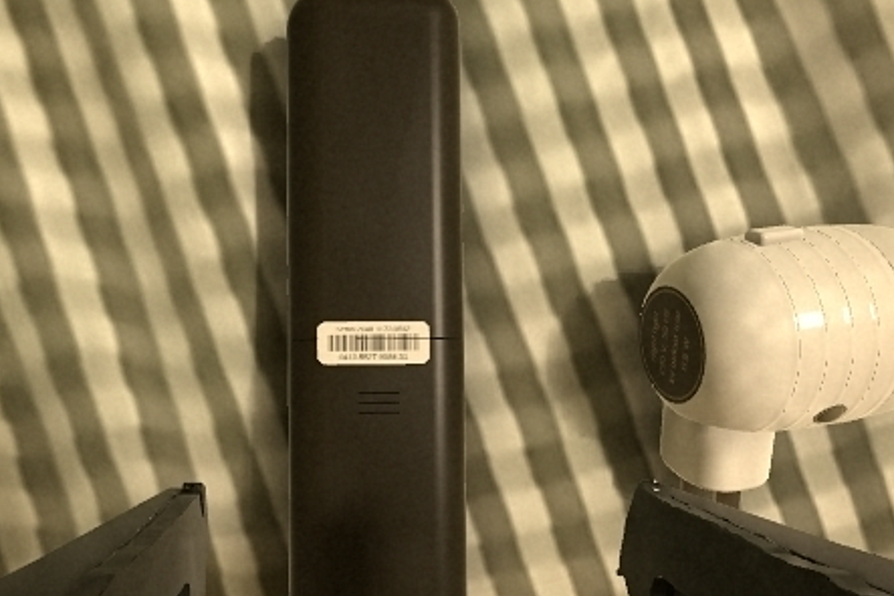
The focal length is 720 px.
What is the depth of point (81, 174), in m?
0.192
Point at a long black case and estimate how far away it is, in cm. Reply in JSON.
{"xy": [372, 190], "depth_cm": 16.1}
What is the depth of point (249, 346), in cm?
18.3
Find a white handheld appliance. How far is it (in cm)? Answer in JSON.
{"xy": [731, 372], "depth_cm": 14.4}
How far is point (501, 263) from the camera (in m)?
0.183
